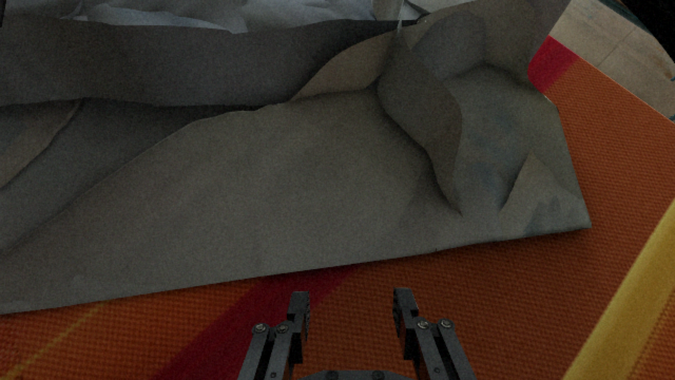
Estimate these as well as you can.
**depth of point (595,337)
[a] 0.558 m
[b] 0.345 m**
b

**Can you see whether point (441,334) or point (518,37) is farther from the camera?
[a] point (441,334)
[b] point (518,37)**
b

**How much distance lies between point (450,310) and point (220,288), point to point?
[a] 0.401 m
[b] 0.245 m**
b

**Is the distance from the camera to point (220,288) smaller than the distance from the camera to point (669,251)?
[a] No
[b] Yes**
b

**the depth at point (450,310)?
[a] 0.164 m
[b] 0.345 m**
b

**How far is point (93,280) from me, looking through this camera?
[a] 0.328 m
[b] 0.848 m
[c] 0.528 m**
a

